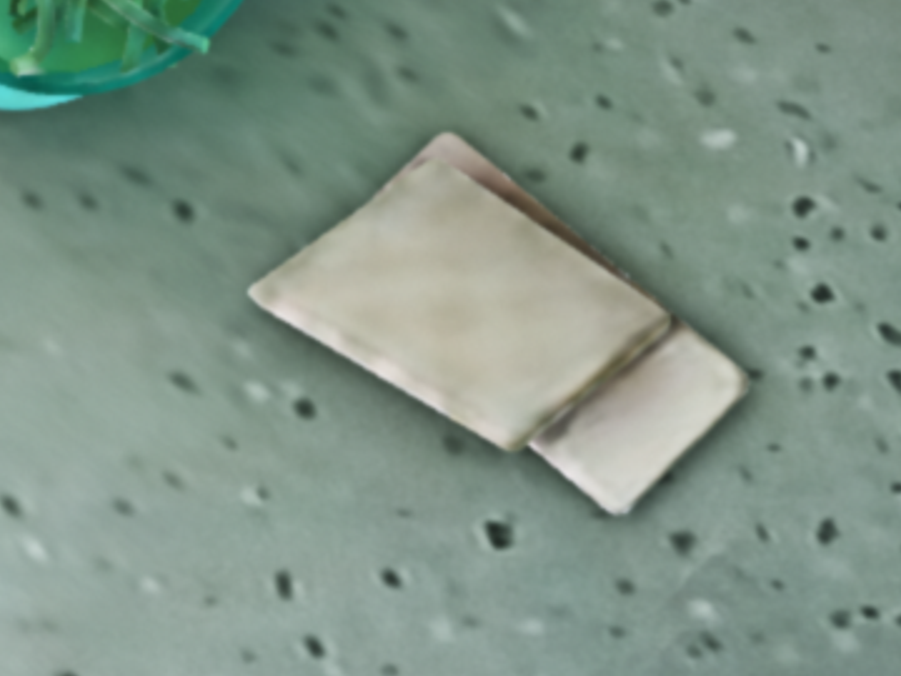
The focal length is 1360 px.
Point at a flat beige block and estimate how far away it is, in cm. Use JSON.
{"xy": [524, 339], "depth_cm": 51.6}
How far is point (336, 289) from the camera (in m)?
0.529
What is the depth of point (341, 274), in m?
0.529
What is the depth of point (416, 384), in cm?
52.1
